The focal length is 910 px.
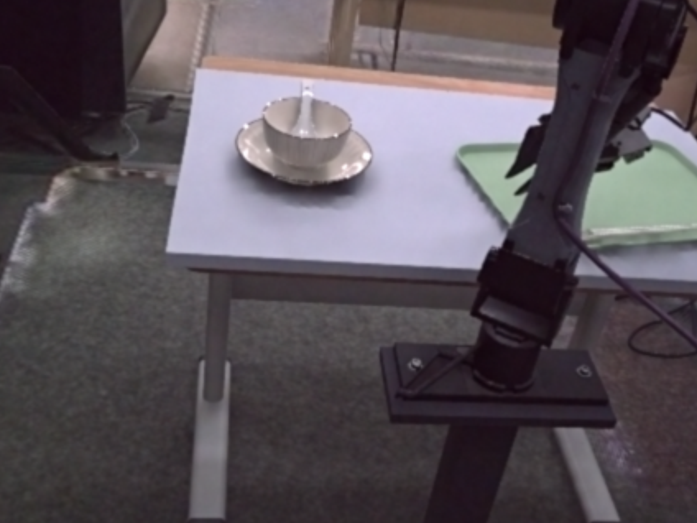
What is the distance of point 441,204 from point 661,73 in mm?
335

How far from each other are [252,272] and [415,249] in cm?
19.6

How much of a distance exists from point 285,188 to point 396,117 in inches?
11.39

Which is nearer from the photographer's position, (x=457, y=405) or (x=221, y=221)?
(x=457, y=405)

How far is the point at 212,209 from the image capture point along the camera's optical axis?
110.4cm

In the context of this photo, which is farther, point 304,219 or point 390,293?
point 390,293

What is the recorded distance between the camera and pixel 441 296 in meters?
1.68

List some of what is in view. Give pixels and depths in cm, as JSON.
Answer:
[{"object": "white bowl", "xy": [288, 145], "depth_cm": 114.1}]

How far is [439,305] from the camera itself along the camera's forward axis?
5.535 feet

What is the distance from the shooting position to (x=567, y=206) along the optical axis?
782mm

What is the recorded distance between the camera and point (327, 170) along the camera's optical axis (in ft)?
3.96

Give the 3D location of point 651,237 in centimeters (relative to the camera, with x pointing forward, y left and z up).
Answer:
(118.1, -39.8, 3.1)

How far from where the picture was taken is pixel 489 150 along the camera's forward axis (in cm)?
131.6

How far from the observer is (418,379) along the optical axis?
0.88 metres

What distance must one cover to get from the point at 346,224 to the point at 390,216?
64mm

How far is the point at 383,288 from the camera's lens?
1653 millimetres

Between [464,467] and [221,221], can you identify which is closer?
[464,467]

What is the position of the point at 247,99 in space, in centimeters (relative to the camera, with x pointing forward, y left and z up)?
(135.8, 15.1, 24.1)
